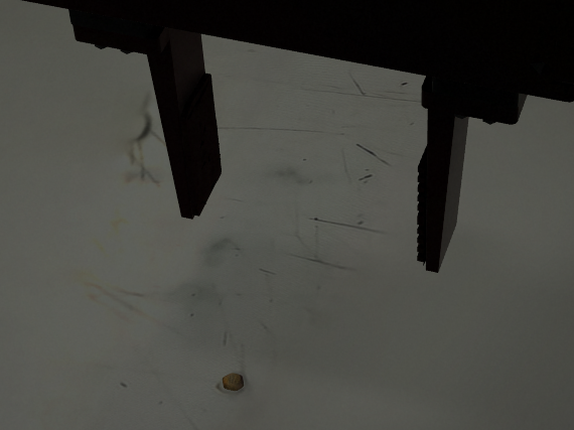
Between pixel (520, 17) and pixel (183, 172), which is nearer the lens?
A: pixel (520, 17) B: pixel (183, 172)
A: pixel (520, 17)

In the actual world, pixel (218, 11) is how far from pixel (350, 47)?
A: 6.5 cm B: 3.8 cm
B: 3.8 cm

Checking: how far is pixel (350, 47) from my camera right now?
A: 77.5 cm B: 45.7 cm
B: 45.7 cm

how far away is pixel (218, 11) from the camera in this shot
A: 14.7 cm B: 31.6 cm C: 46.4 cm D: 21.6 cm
C: 46.4 cm

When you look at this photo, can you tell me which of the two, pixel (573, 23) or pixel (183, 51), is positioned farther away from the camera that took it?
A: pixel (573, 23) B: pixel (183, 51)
B: pixel (183, 51)

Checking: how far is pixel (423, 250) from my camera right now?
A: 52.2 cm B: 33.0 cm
A: 52.2 cm

